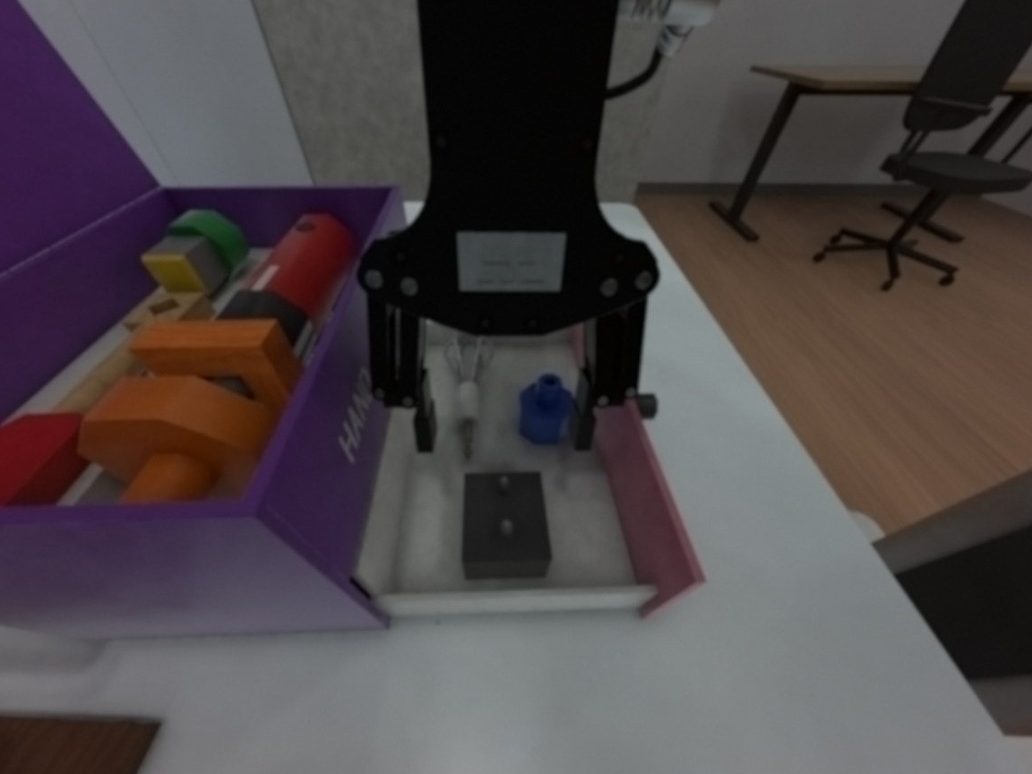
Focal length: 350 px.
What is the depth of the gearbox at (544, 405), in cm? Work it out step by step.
Actual size ≈ 4.6 cm
Edge pixels: (541, 445), (547, 373)
Size in pixels = √((547 - 541)² + (445 - 373)²) = 72 px
Depth = focal length · actual size / size in pixels = 350 · 4.6 / 72 = 22.4 cm
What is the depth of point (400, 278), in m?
0.102
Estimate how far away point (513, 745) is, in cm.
13.9
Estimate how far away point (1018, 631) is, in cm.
27.8
